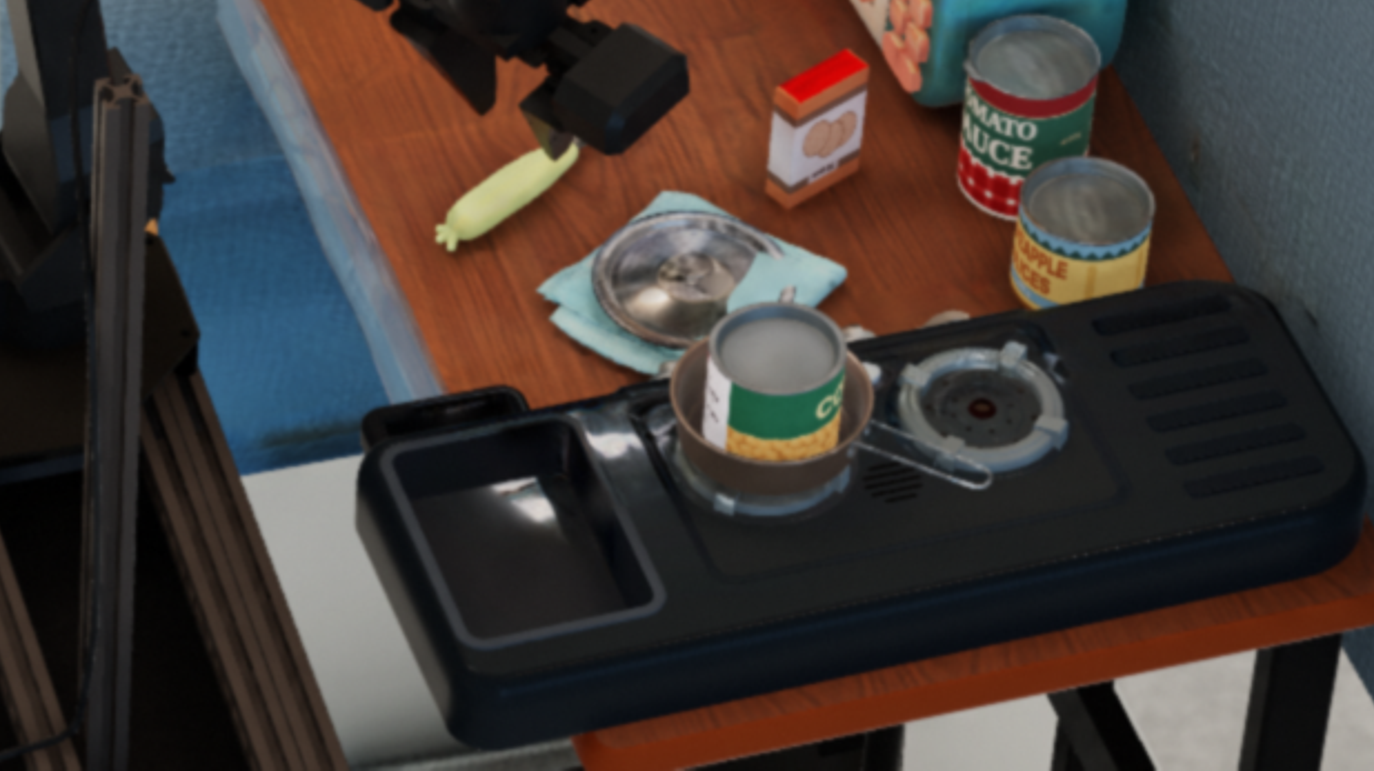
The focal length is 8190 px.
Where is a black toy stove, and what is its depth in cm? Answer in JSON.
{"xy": [1137, 496], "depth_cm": 390.9}
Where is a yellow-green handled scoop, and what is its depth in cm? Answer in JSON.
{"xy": [472, 216], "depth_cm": 405.8}
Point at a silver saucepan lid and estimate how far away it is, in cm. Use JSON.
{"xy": [683, 261], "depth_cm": 403.0}
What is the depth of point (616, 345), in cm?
401.0
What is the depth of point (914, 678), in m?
3.864
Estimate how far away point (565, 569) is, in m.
3.885
